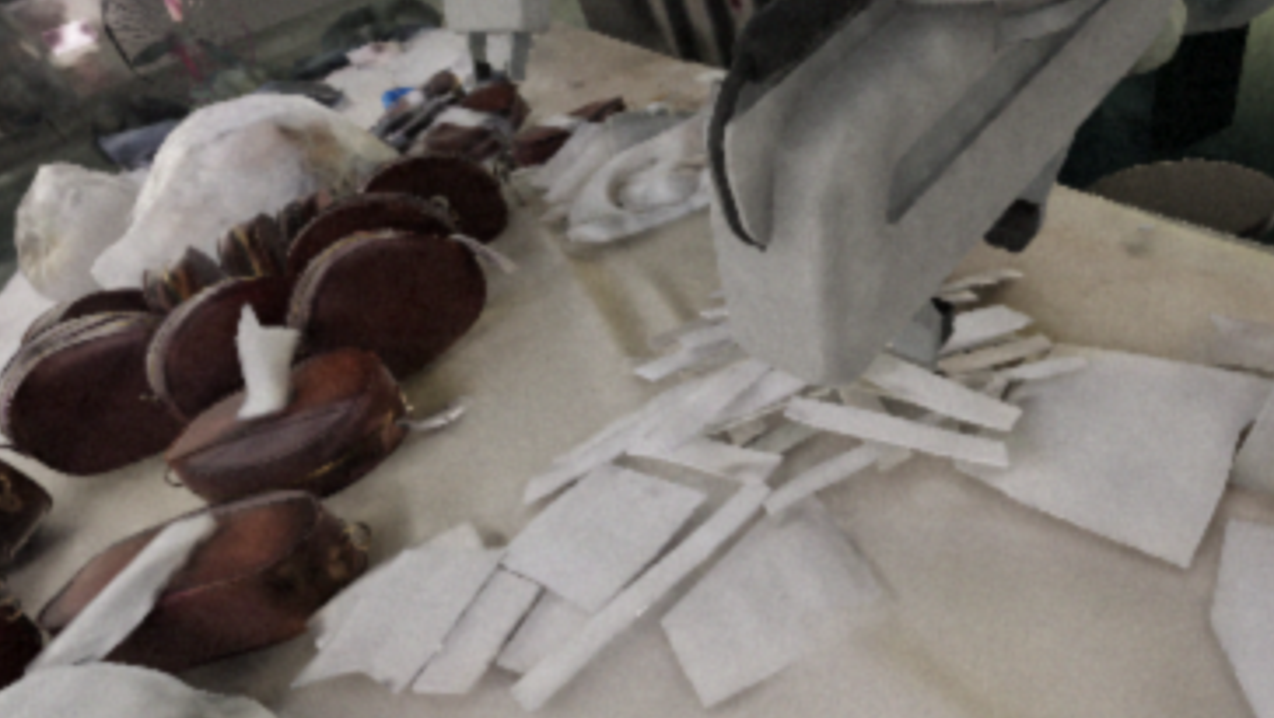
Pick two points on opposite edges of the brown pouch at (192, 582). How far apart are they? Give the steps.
Physical span ≈ 12.8 cm
Edges: (175, 518), (213, 661)
Span in pixels = √((213 - 175)² + (661 - 518)²) = 148 px
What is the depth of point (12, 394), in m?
0.832
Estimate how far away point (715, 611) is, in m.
0.501
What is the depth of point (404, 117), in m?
1.361
